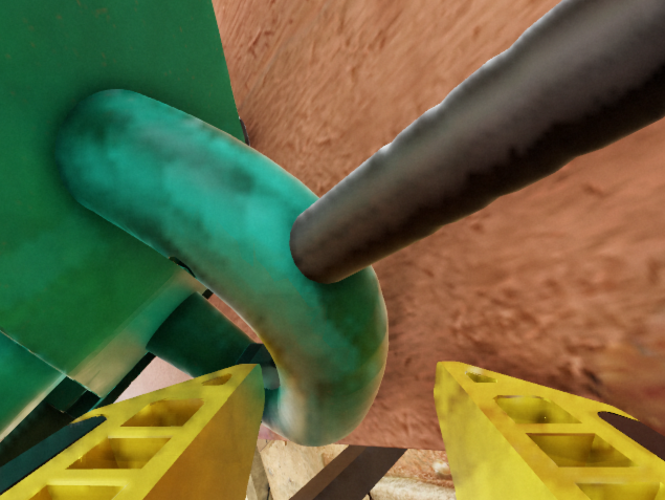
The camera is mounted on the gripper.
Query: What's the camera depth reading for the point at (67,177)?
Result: approx. 2.5 in
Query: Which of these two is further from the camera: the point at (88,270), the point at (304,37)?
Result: the point at (304,37)
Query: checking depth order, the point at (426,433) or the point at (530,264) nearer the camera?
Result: the point at (530,264)
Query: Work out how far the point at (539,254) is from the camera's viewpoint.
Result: approx. 3.1 in
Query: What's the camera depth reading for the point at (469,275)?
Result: approx. 3.6 in
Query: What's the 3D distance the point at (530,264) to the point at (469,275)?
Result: approx. 0.6 in
